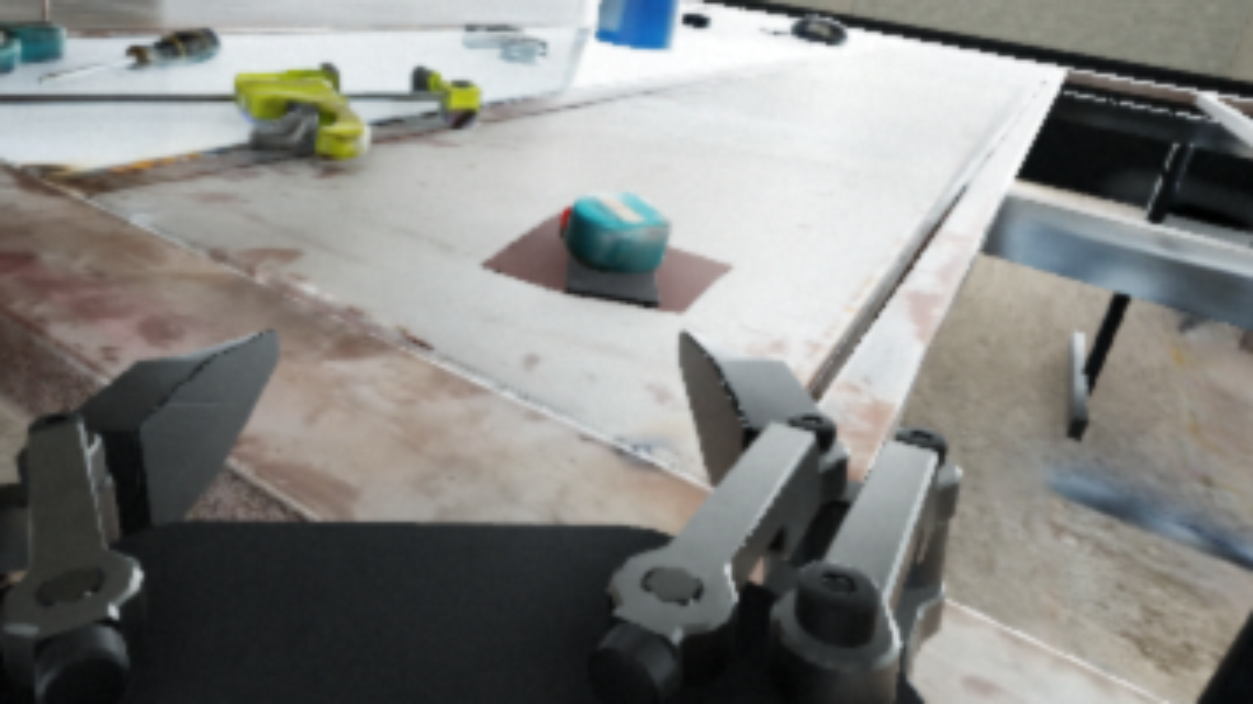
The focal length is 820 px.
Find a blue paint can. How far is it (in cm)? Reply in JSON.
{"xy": [624, 8], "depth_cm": 151.4}
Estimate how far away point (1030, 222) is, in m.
1.010
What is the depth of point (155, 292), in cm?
38.3
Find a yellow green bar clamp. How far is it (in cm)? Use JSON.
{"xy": [302, 110], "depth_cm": 66.2}
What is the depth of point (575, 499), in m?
0.284
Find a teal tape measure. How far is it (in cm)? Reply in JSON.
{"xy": [635, 222], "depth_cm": 46.1}
